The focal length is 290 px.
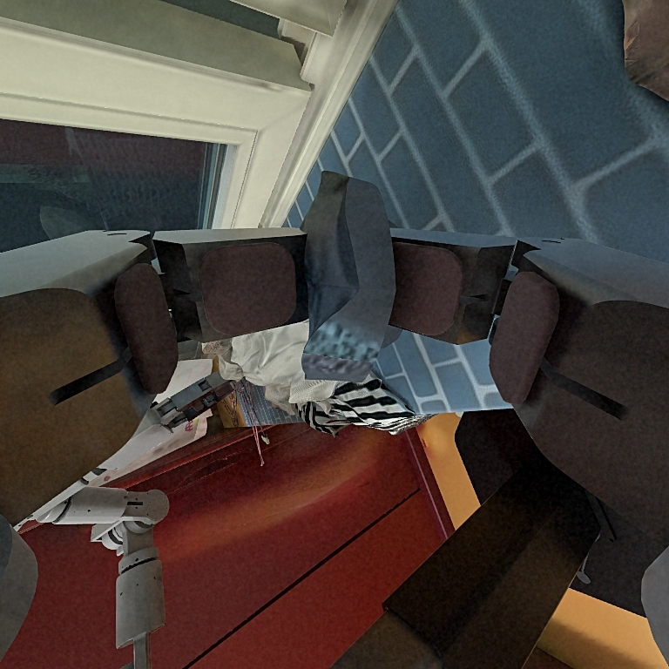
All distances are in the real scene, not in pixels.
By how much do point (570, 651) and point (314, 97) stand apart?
1838 millimetres

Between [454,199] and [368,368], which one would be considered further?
[454,199]

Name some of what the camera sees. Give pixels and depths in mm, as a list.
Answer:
- blue crumpled cloth (365, 306): 83 mm

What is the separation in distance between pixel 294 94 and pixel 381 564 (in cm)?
157.1

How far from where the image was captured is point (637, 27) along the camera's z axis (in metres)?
0.124

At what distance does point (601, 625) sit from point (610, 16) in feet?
5.179

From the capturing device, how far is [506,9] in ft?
0.558

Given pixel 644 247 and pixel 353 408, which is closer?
pixel 644 247

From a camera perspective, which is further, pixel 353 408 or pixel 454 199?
pixel 353 408

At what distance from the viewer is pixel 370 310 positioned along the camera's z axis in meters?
0.084

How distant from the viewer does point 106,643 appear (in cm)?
82.9

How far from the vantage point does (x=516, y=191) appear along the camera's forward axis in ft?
0.620

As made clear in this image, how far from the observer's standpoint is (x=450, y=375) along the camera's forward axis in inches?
10.55

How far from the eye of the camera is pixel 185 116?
0.826 feet

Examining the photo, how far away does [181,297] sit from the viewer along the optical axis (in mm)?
95

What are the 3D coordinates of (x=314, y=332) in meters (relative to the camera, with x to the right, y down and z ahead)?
(-0.006, -0.001, 0.084)

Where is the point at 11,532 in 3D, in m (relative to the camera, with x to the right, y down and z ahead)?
(-0.044, 0.027, 0.040)

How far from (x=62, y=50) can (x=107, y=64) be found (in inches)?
0.91
